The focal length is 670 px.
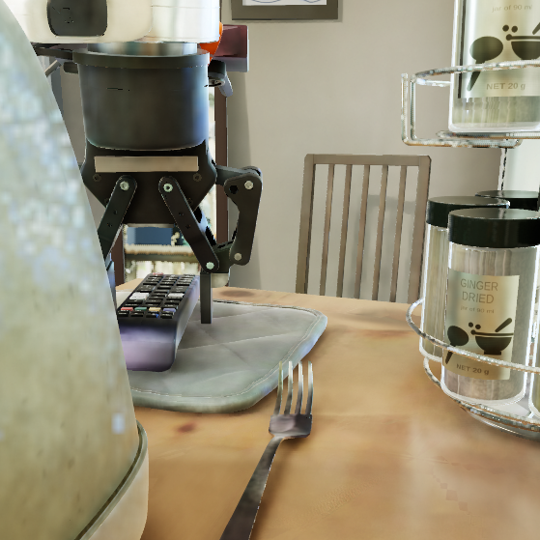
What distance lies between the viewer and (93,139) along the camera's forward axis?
39.5 centimetres

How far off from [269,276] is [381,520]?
83.45 inches

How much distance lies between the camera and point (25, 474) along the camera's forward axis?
0.504 ft

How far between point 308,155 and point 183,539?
185.6cm

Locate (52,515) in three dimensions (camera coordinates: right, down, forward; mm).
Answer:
(-55, 62, 164)

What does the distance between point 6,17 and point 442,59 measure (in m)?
2.217

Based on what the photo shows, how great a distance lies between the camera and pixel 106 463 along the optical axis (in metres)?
0.192

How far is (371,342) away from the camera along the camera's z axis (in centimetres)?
48.6

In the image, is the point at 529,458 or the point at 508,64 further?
the point at 529,458

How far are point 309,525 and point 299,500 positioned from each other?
1.9 cm

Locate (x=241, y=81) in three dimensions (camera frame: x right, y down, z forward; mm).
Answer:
(-93, -609, 2247)

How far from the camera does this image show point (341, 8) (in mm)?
2194

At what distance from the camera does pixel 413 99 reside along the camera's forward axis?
37.4 cm

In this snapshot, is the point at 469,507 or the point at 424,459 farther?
the point at 424,459

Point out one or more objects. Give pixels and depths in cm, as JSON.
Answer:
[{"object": "chair", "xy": [404, 161], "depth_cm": 193.2}]

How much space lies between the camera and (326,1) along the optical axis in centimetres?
216.8

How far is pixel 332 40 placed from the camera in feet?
7.261

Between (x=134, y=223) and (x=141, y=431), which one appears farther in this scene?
(x=134, y=223)
